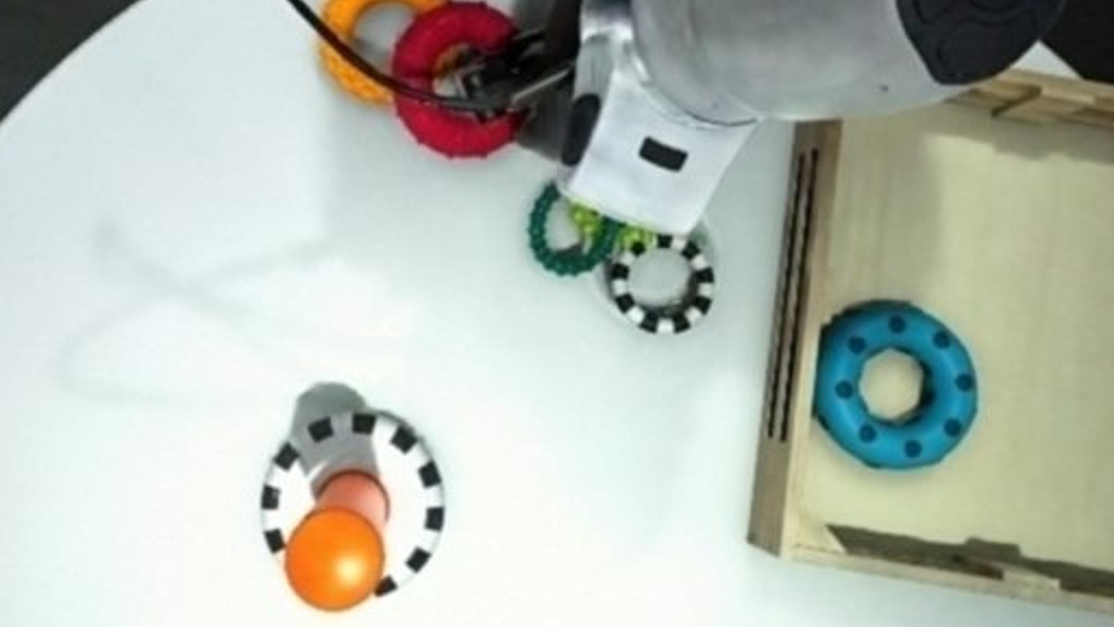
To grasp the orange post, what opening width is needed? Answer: 10.5cm
